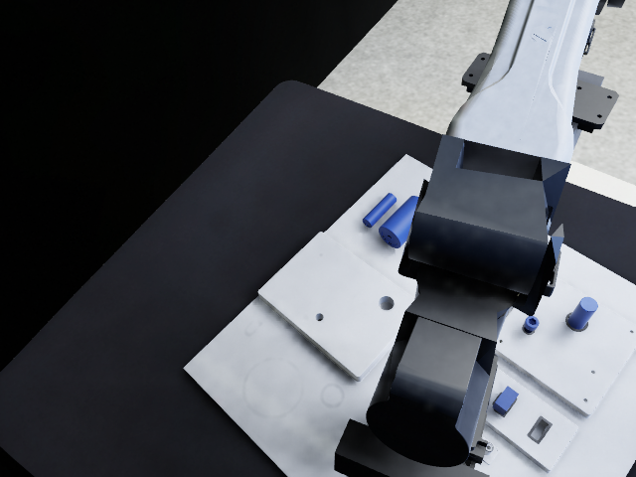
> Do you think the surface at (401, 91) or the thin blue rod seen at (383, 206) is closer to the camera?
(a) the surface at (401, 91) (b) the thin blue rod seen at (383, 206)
(b)
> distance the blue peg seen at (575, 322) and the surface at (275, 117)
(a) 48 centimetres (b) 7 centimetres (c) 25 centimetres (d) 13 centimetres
(a)
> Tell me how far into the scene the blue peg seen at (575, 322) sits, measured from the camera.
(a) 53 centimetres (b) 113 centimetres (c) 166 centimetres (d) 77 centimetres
(a)
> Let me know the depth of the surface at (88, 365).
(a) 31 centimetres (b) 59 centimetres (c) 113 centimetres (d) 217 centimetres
(b)
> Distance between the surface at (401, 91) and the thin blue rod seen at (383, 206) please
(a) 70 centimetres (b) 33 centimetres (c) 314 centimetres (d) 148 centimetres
(d)
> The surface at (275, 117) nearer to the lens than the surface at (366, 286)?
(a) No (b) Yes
(a)
